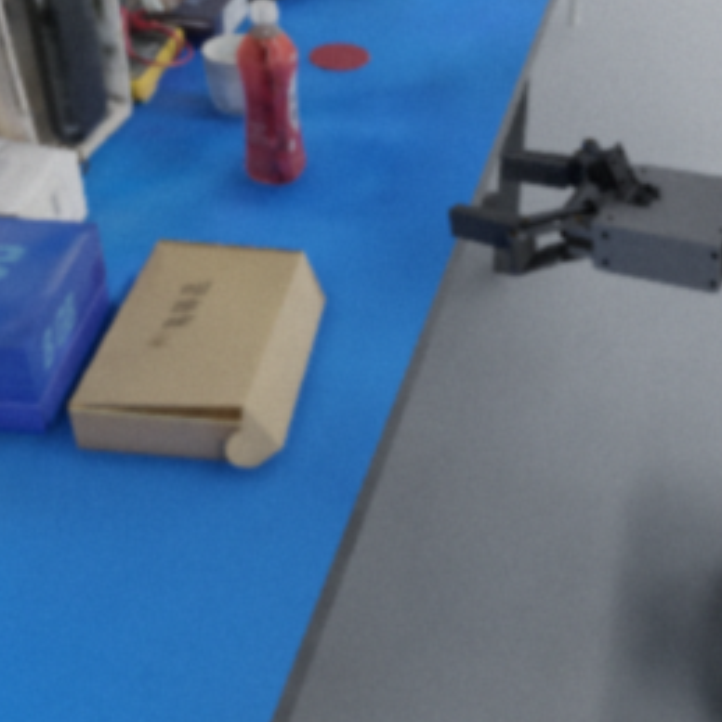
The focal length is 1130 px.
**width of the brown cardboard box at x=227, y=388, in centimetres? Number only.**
18.5

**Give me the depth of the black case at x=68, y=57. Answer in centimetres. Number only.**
129.9

